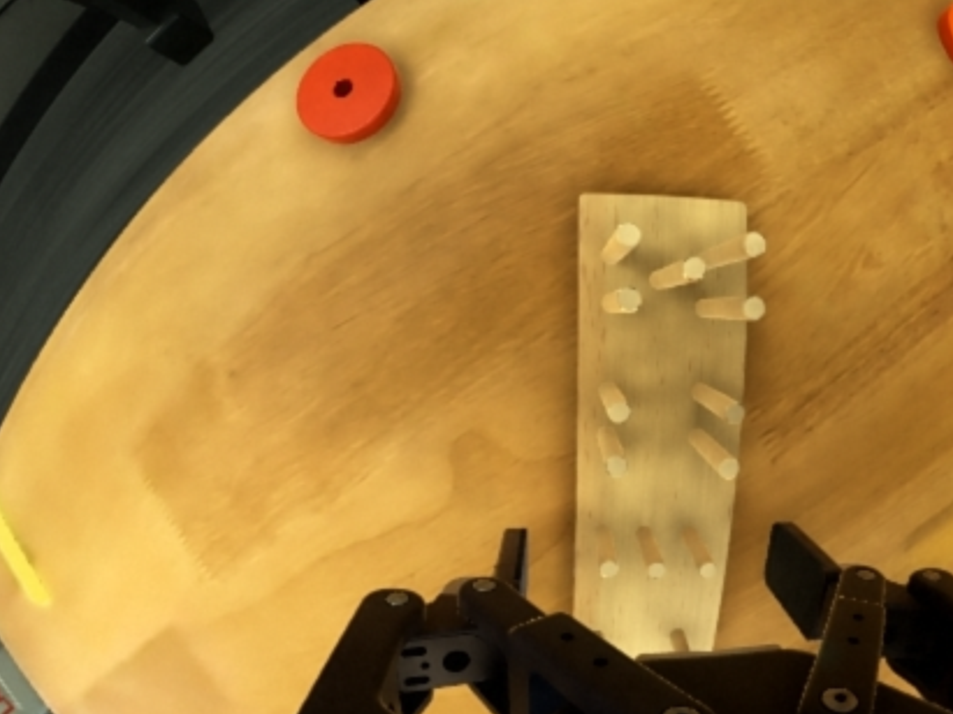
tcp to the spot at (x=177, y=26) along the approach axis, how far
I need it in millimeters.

Still 33 millimeters.

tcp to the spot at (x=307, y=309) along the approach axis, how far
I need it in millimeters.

Still 15 millimeters.

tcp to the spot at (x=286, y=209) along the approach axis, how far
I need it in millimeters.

Still 15 millimeters.

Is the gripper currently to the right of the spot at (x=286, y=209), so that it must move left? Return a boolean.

true

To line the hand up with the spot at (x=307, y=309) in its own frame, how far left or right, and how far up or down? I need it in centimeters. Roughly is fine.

To line the gripper up with the spot at (x=307, y=309) in its own frame, it should move 12 centimeters to the left and 8 centimeters up.

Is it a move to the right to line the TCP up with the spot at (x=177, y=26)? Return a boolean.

false

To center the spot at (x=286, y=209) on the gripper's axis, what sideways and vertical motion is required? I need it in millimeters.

Go 124 millimeters to the left and 112 millimeters up.

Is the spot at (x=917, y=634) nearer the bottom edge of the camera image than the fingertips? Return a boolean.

True.

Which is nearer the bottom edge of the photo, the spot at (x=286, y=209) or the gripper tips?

The gripper tips are nearer the bottom of the photo than the spot at (x=286, y=209).

